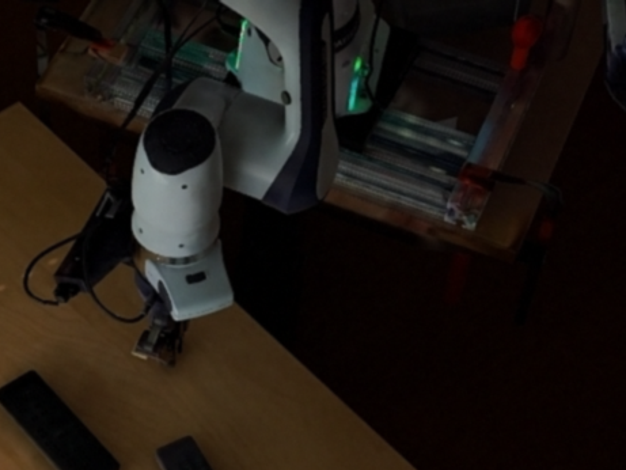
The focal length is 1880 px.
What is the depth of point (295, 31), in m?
1.73
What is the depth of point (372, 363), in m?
3.00
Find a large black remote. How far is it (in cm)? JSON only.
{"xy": [59, 429], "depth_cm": 197.8}
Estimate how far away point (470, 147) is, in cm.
224.4
